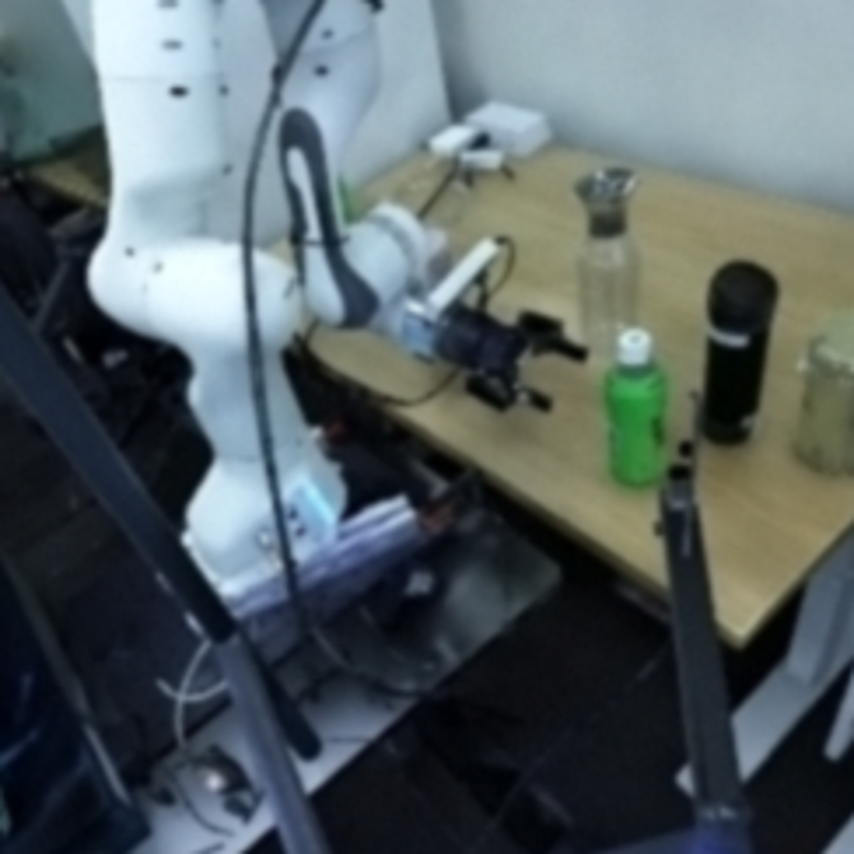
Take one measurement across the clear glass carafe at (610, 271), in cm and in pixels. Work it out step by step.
Real span ≈ 8.8 cm
Opposite edges: (574, 273), (643, 270)
Span in pixels = √((643 − 574)² + (273 − 270)²) = 69 px
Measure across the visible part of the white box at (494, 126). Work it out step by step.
Real span ≈ 20.4 cm
Opposite edges: (462, 119), (552, 141)
Span in pixels = √((552 − 462)² + (141 − 119)²) = 93 px
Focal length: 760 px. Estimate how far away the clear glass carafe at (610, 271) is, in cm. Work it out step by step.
Depth = focal length × real span ÷ span in pixels = 760 × 8.8 ÷ 69 = 96.9 cm
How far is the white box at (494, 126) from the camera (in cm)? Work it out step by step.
Depth = focal length × real span ÷ span in pixels = 760 × 20.4 ÷ 93 = 166.7 cm
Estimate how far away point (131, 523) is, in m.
0.513
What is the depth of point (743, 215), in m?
1.256
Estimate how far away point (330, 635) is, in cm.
90.3
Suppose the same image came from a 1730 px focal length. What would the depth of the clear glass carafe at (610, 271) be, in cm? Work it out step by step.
Depth = focal length × real span ÷ span in pixels = 1730 × 8.8 ÷ 69 = 220.6 cm
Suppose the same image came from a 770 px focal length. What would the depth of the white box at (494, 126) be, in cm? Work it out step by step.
Depth = focal length × real span ÷ span in pixels = 770 × 20.4 ÷ 93 = 168.9 cm
